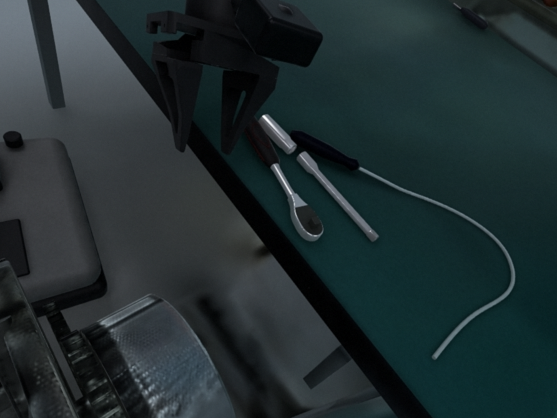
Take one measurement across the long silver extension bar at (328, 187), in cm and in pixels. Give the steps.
Real size ≈ 14.9 cm
Edges: (299, 154), (375, 239)
Size in pixels = sqrt((375 - 299)^2 + (239 - 154)^2) = 114 px
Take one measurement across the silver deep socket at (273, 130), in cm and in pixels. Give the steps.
Real size ≈ 6.6 cm
Edges: (260, 117), (293, 151)
Size in pixels = sqrt((293 - 260)^2 + (151 - 117)^2) = 47 px
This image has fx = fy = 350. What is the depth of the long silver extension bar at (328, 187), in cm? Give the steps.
Distance = focal length * real size / size in pixels = 350 * 14.9 / 114 = 45.7 cm
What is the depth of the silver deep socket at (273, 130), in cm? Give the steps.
Distance = focal length * real size / size in pixels = 350 * 6.6 / 47 = 49.1 cm
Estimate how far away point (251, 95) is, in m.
0.289
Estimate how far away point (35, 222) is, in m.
0.821
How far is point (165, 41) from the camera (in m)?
0.283
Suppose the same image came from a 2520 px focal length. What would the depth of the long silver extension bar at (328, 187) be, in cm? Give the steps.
Distance = focal length * real size / size in pixels = 2520 * 14.9 / 114 = 329.4 cm
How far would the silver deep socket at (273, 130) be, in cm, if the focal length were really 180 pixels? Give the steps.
Distance = focal length * real size / size in pixels = 180 * 6.6 / 47 = 25.3 cm
